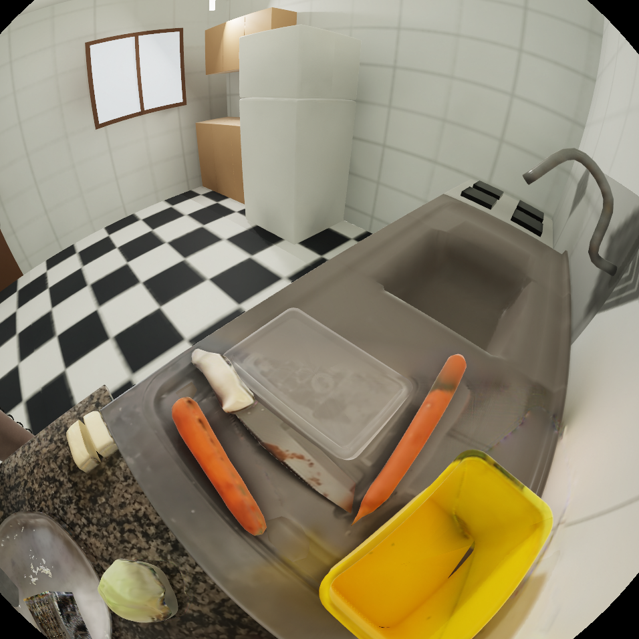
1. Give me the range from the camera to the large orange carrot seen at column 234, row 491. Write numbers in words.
twenty-five centimetres
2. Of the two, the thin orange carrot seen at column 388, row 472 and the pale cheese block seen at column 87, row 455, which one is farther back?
the pale cheese block
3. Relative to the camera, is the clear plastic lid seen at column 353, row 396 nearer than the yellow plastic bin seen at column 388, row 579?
nope
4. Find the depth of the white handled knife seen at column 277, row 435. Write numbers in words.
thirty-two centimetres
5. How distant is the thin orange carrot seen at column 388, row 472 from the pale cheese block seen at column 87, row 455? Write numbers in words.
fifty-two centimetres
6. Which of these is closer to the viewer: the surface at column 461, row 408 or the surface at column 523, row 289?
the surface at column 461, row 408
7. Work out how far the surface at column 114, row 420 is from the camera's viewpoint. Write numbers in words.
thirty-one centimetres
